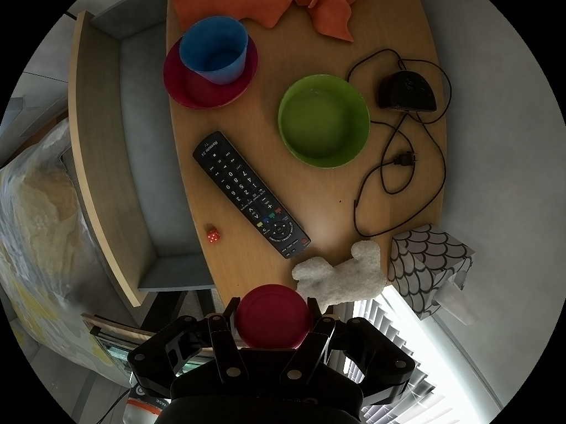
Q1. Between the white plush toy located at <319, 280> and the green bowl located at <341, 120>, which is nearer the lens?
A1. the green bowl

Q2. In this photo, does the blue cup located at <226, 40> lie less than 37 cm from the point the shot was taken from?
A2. yes

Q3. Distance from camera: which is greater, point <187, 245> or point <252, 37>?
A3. point <187, 245>

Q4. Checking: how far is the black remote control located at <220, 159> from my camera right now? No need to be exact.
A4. 24 cm

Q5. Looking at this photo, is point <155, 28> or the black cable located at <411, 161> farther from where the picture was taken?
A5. point <155, 28>

